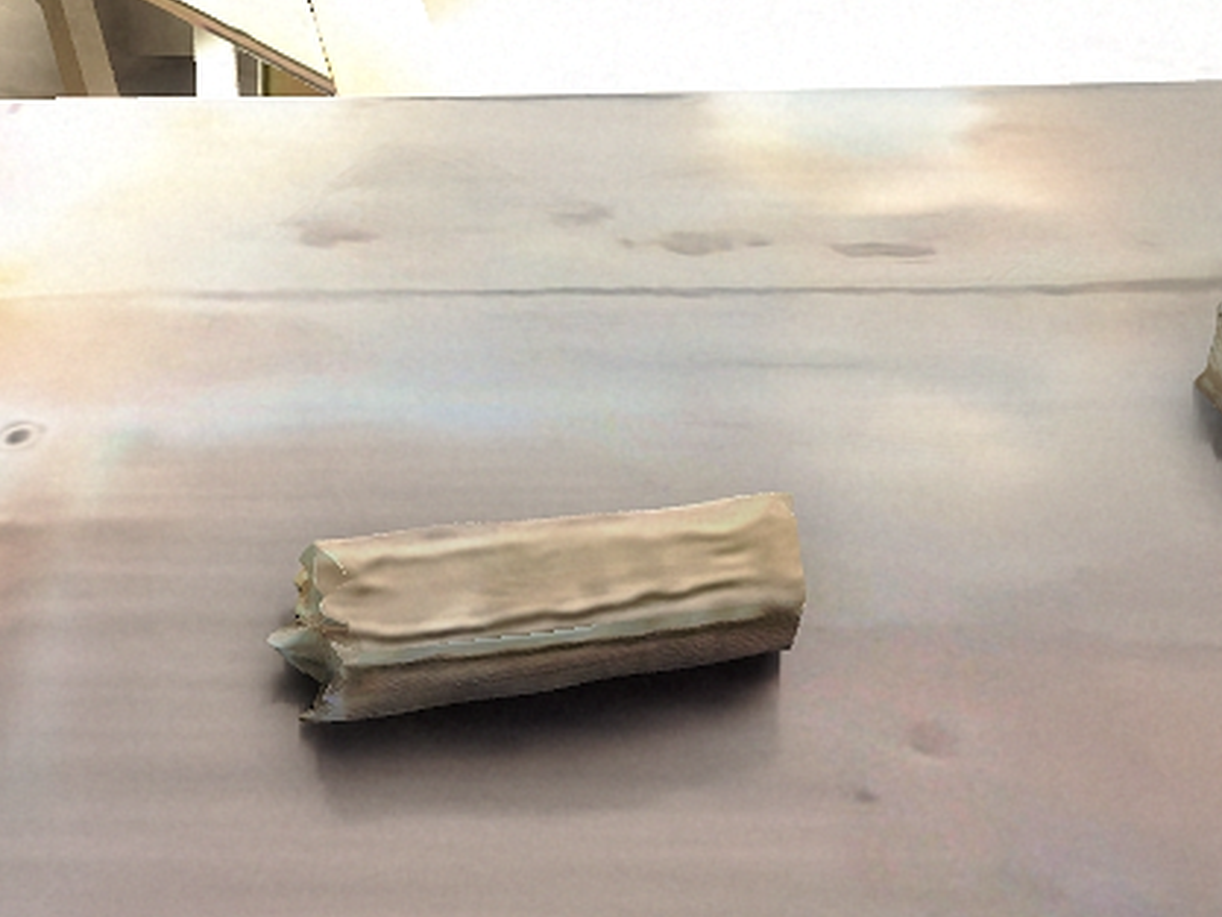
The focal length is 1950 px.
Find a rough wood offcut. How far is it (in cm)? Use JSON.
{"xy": [484, 613], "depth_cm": 21.5}
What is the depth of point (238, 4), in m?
0.52
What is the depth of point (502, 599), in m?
0.22
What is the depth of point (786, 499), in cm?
22.8
